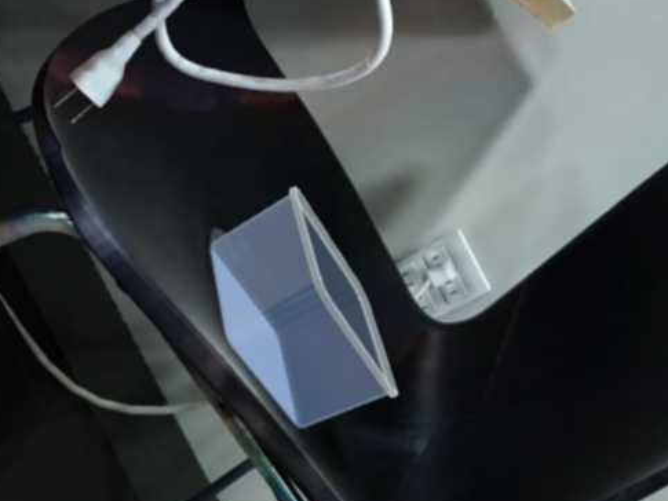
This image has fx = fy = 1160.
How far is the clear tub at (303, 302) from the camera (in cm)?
85.4
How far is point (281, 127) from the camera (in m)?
1.06
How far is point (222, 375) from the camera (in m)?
0.71
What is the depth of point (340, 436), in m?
0.94
